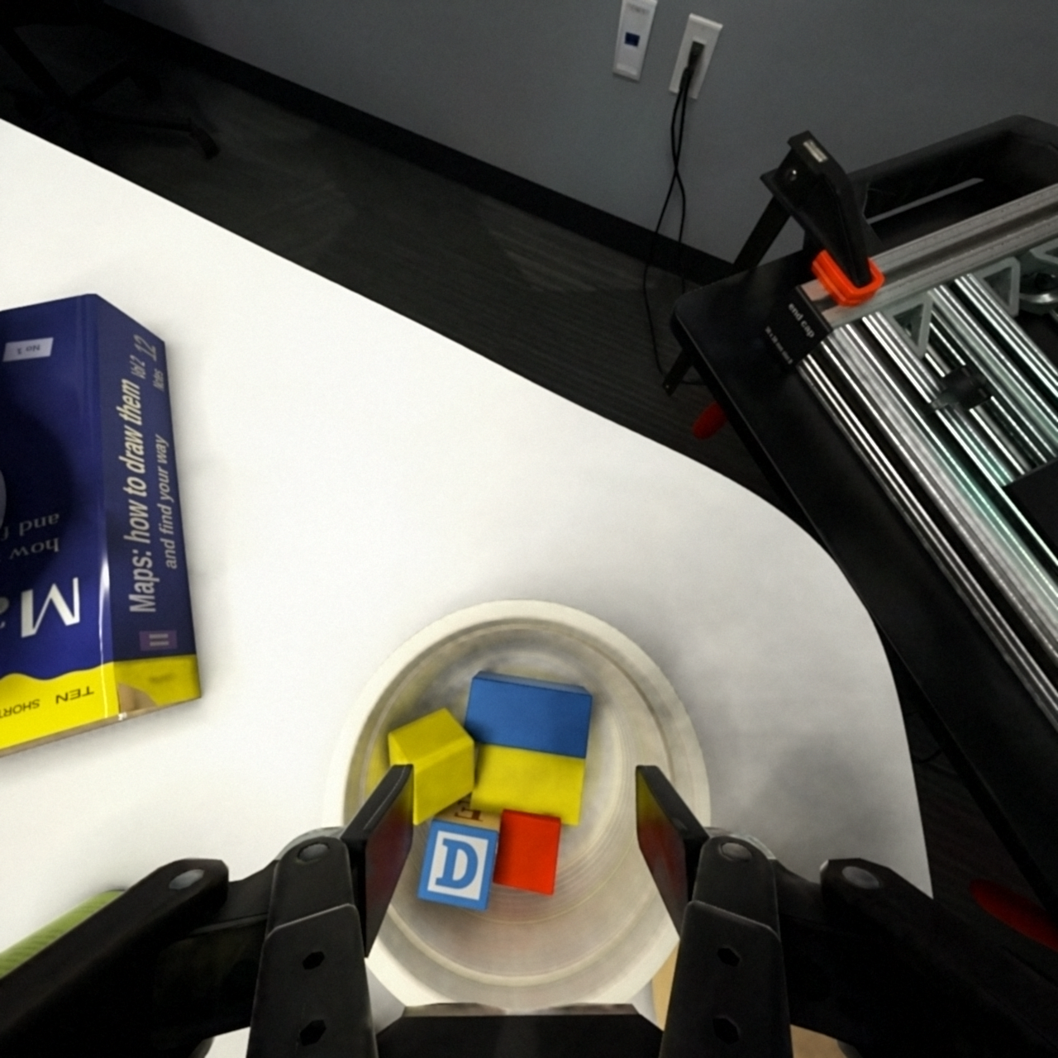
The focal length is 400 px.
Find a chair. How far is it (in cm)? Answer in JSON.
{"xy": [73, 6], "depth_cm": 100.4}
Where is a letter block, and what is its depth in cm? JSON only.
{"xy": [445, 859], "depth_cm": 16.5}
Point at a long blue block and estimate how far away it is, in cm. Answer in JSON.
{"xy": [564, 727], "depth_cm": 18.9}
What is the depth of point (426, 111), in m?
1.21
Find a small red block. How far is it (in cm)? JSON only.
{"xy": [534, 836], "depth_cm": 17.7}
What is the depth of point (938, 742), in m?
0.24
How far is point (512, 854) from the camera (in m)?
0.18
